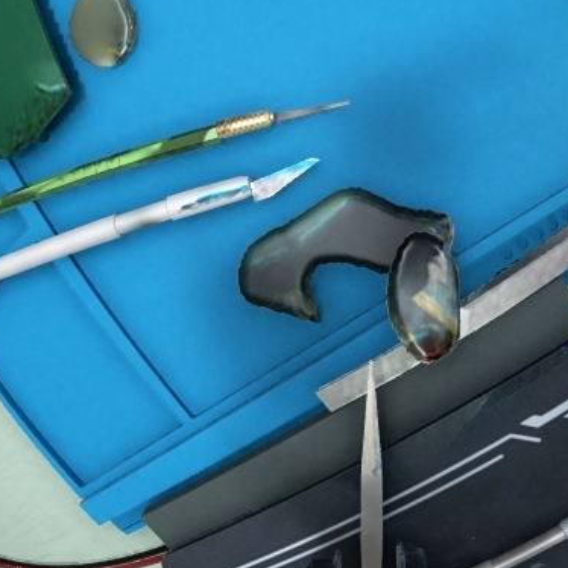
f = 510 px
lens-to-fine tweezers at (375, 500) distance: 16.3 centimeters.
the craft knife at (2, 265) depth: 18.3 centimeters.
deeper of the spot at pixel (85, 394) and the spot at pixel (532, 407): The spot at pixel (85, 394).
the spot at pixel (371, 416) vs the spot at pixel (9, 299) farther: The spot at pixel (9, 299).
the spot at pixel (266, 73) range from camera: 15.9 centimeters.
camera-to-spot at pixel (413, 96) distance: 15.3 centimeters.
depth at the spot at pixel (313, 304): 17.0 centimeters.
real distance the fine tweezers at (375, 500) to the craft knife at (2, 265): 16.8 centimeters.
